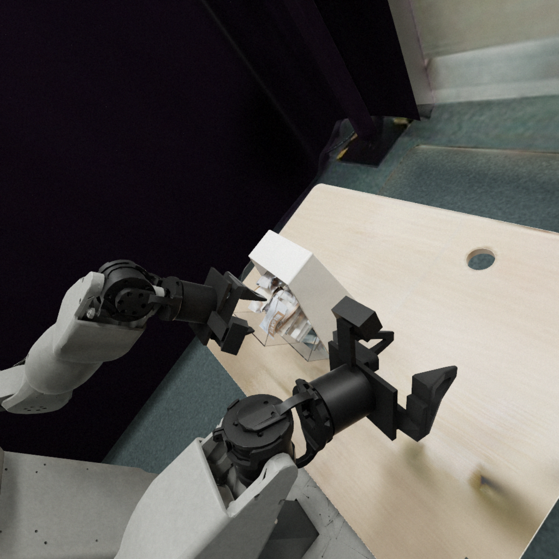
Prompt: Along the viewing direction, how far away is point <272, 452>?
Response: Its depth is about 11.2 in.

Prompt: How far from point <356, 446> is point <285, 510>?
Response: I'd say 22.2 in.

Prompt: Seen from the camera, which is farther off, point <191, 17> or point <285, 510>?
Response: I'd go with point <191, 17>.

Prompt: Camera-to-point <485, 408> range?
Response: Depth: 20.0 in.

Prompt: What is the distance between the camera and point <513, 224>?
Response: About 24.4 in from the camera.

Prompt: Depth ordering question: point <356, 446> in front of point <265, 488> relative to the camera? (yes/no)
Response: no

